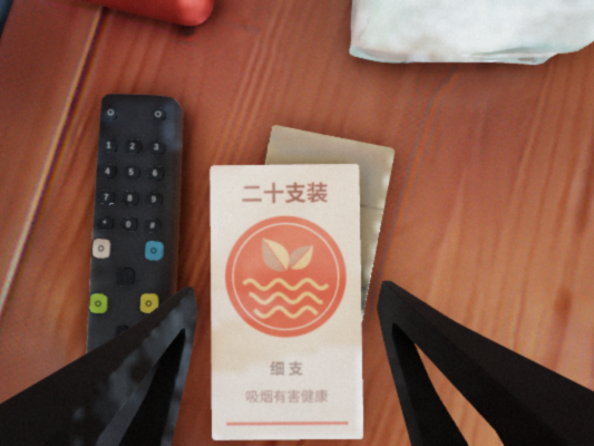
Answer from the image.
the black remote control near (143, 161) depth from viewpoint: 0.130 meters
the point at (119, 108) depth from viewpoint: 0.130 meters
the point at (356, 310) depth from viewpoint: 0.112 meters
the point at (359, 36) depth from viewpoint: 0.132 meters
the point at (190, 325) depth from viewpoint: 0.105 meters
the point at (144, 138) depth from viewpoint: 0.130 meters
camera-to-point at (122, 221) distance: 0.128 meters
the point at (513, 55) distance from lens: 0.149 meters
